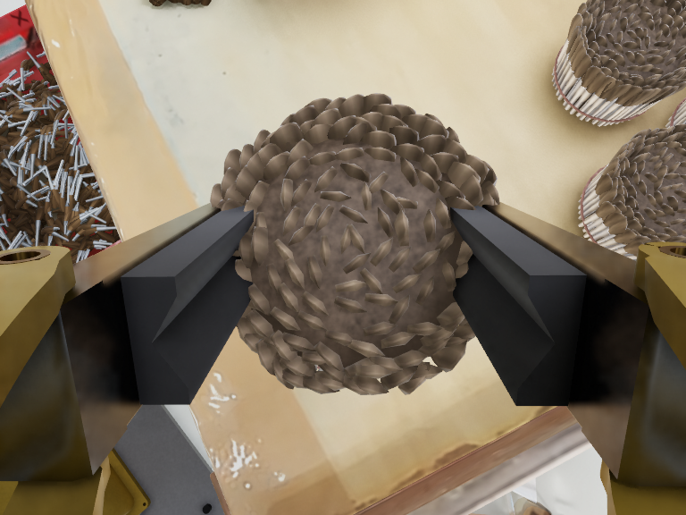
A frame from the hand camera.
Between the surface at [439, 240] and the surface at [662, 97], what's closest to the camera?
surface at [439, 240]
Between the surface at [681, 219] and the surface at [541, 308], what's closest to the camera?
surface at [541, 308]
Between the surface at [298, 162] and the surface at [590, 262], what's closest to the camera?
surface at [590, 262]
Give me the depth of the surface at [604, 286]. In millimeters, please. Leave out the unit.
57
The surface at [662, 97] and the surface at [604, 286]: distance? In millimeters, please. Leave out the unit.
262
